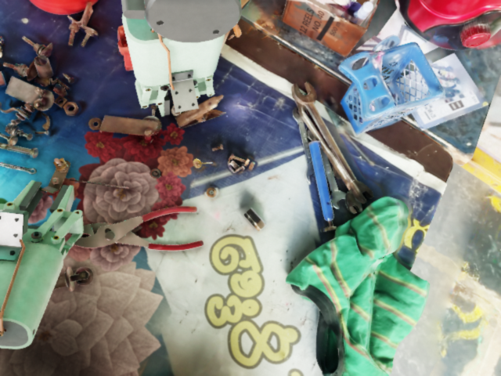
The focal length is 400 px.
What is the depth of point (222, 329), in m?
0.523
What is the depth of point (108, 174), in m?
0.544
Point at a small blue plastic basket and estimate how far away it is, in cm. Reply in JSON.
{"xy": [383, 93], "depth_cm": 51.6}
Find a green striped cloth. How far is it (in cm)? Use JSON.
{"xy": [363, 334], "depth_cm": 53.4}
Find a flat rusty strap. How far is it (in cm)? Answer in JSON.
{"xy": [152, 123], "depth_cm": 55.1}
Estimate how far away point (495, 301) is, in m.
1.482
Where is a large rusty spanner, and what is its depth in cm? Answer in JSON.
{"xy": [297, 96], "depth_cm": 59.2}
